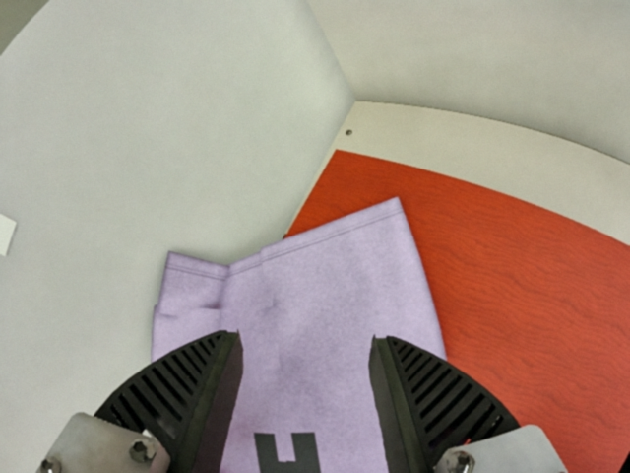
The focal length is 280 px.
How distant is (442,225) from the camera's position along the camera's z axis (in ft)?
0.810

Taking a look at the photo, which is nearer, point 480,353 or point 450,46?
point 480,353

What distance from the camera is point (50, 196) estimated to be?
0.164m

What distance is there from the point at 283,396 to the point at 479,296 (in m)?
0.206

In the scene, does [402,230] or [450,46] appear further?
[450,46]

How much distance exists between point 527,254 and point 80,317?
1.443ft

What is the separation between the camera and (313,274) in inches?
11.03

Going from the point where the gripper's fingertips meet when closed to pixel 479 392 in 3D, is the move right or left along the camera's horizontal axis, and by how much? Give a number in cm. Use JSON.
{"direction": "right", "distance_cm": 5.7}

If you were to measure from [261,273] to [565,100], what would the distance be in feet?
1.578

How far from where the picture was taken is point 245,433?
0.238 m

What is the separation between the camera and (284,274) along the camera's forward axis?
0.294 m

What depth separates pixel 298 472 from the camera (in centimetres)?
20.2

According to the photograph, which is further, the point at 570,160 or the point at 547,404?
the point at 570,160

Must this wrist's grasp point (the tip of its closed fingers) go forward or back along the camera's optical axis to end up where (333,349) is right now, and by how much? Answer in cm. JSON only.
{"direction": "forward", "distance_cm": 13.4}

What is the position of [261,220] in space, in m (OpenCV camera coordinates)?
(-0.078, -0.024, 0.402)

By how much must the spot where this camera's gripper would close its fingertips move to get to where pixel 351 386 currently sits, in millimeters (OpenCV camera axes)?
(36, 84, 113)

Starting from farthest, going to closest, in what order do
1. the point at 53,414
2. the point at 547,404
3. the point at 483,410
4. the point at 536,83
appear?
the point at 536,83 → the point at 53,414 → the point at 547,404 → the point at 483,410

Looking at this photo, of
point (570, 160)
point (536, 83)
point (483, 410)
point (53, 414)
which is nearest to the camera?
point (483, 410)

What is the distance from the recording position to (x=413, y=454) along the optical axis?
2.06 inches

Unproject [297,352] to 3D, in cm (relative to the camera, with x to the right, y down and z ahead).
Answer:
(-1.7, 11.2, 25.4)

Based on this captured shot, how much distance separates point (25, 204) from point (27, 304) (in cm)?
9.6

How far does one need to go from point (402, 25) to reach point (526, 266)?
1.135ft

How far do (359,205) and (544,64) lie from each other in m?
0.324

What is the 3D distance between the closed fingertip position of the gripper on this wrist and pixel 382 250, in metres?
0.169

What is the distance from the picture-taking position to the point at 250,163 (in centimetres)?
35.2

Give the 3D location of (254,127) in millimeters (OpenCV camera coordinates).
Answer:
(-79, -141, 337)

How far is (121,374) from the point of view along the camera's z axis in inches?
10.21
